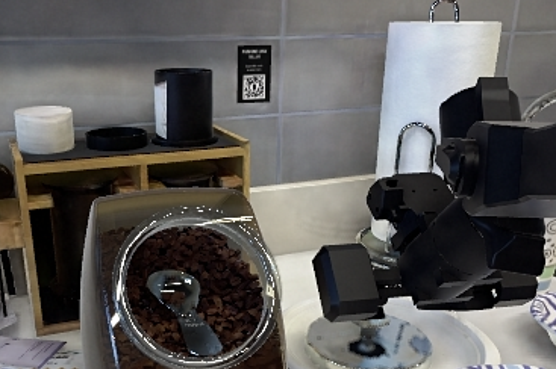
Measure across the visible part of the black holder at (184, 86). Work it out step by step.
Real size ≈ 6.8 cm
Opposite edges: (154, 108), (213, 108)
Size in the image = 213 - 154 = 59 px
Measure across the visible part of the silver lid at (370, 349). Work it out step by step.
Real size ≈ 12.6 cm
Opposite edges: (304, 349), (432, 349)
Size in the image = 432 - 304 = 128 px
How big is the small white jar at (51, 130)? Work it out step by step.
Real size ≈ 5.9 cm
Opposite edges: (17, 130), (72, 130)
Size in the image = 72 - 17 = 55 px
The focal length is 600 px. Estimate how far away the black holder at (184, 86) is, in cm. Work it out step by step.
Distance = focal length * real size / size in the image = 600 * 6.8 / 59 = 69.2 cm
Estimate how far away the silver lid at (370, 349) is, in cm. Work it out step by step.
Distance = focal length * real size / size in the image = 600 * 12.6 / 128 = 59.1 cm
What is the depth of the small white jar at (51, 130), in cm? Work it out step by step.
Distance = focal length * real size / size in the image = 600 * 5.9 / 55 = 64.4 cm
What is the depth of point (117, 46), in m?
0.737
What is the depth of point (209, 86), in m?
0.685
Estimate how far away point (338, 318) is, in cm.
48.5
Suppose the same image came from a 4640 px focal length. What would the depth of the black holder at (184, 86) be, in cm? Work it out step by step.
Distance = focal length * real size / size in the image = 4640 * 6.8 / 59 = 534.8 cm
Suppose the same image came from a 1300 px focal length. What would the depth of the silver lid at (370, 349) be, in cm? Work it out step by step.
Distance = focal length * real size / size in the image = 1300 * 12.6 / 128 = 128.0 cm
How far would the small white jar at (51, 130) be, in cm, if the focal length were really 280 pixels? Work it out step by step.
Distance = focal length * real size / size in the image = 280 * 5.9 / 55 = 30.0 cm
